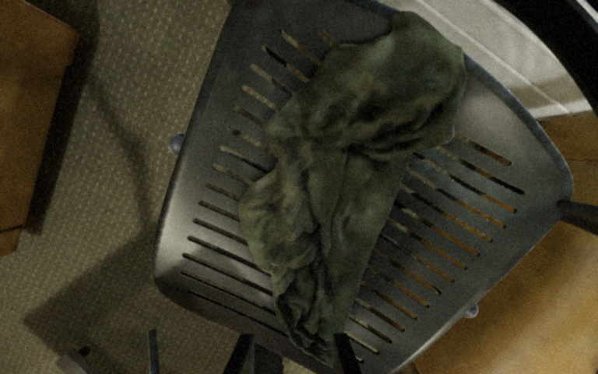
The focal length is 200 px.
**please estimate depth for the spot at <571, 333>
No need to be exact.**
33 cm

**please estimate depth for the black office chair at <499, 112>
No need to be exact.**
25 cm

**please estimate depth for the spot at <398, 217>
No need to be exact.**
30 cm

